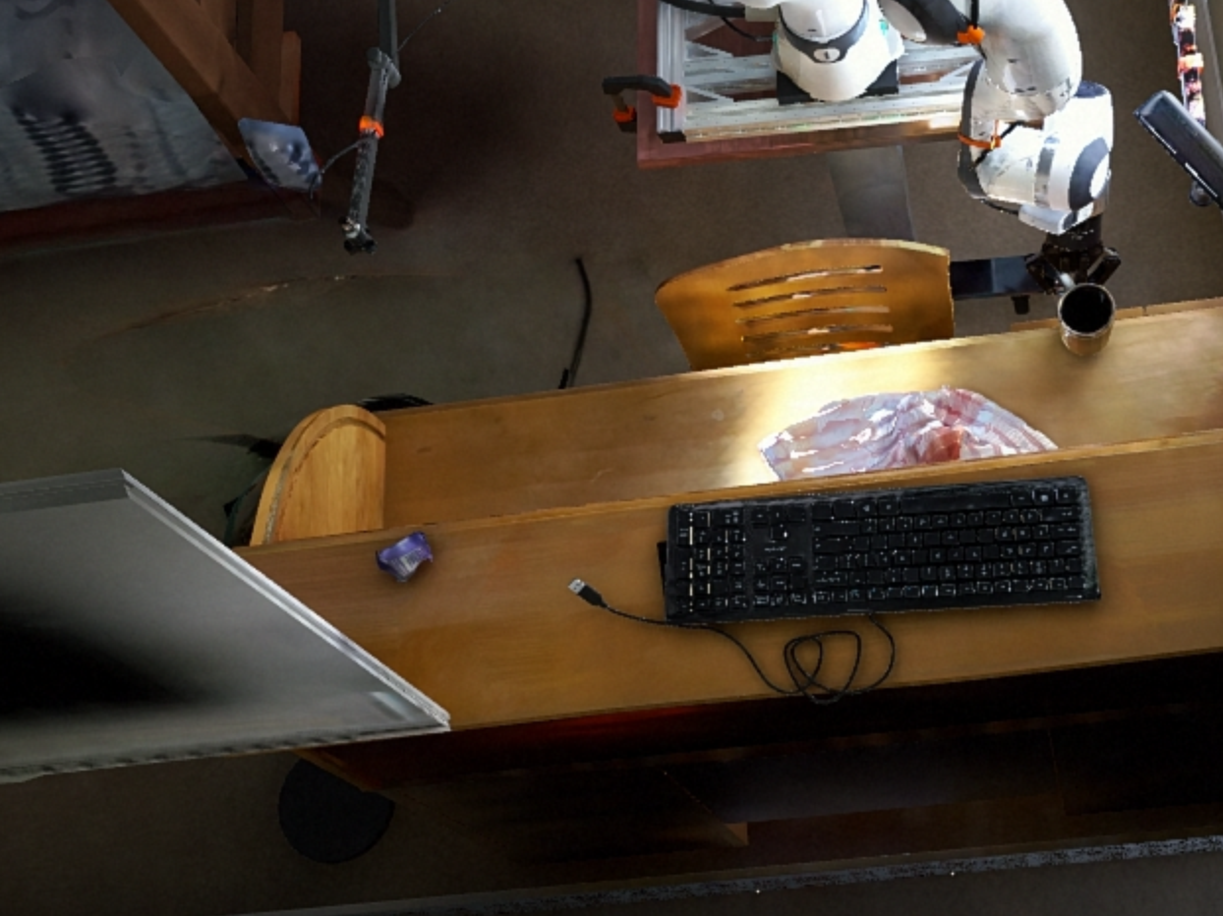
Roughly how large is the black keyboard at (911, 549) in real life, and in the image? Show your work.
True span: about 45.3 cm
Edge pixels: (659, 565), (1092, 538)
Span in the image = sqrt((1092 - 659)^2 + (565 - 538)^2) = 434 px
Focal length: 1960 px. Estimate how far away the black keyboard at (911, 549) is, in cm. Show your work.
Distance = focal length * true span / span in the image = 1960 * 45.3 / 434 = 204.6 cm
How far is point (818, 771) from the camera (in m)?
2.59
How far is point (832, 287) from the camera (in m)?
2.69
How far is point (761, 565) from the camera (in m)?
2.05
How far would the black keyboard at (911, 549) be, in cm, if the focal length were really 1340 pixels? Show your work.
Distance = focal length * true span / span in the image = 1340 * 45.3 / 434 = 139.9 cm
